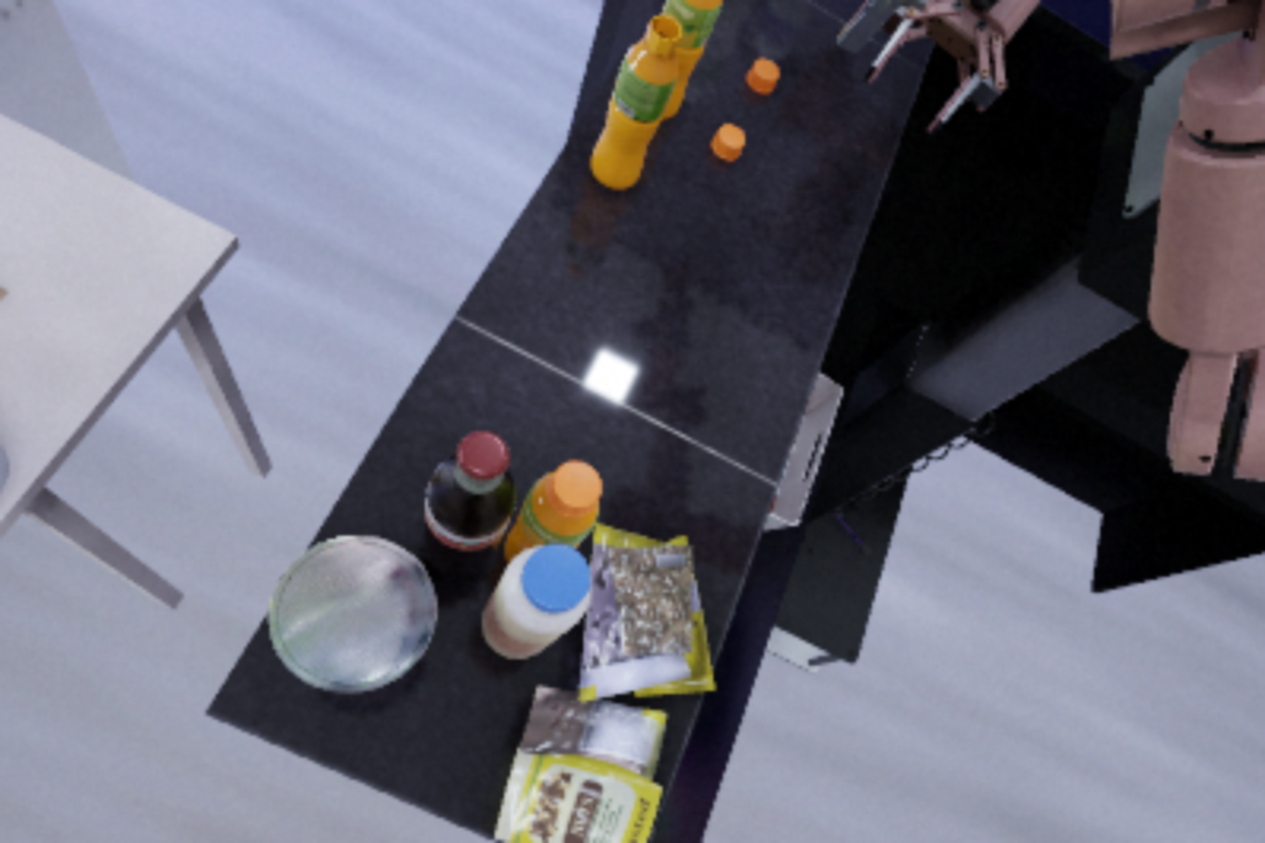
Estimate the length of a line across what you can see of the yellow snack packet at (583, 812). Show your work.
Real size ≈ 11.0 cm
Opposite edges: (507, 780), (646, 840)
Size in the image = √((646 − 507)² + (840 − 780)²) = 151 px
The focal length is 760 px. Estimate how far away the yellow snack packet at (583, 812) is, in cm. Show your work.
Depth = focal length × real size ÷ size in the image = 760 × 11.0 ÷ 151 = 55.4 cm
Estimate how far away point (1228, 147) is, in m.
0.367
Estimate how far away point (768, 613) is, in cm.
108.7
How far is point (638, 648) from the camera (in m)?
0.552
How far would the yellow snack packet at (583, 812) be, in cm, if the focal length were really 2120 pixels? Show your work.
Depth = focal length × real size ÷ size in the image = 2120 × 11.0 ÷ 151 = 154.4 cm
